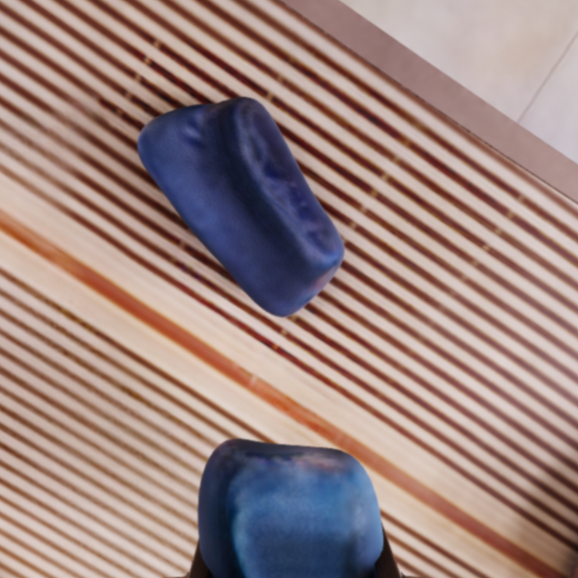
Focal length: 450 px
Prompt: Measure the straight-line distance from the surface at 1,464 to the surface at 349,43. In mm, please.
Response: approximately 251 millimeters

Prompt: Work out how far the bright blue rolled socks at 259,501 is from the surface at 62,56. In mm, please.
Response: approximately 196 millimeters

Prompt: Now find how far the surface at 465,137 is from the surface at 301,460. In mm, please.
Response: approximately 153 millimeters

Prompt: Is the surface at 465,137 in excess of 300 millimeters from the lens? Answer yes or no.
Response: no

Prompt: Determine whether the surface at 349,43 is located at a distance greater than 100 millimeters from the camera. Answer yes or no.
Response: yes

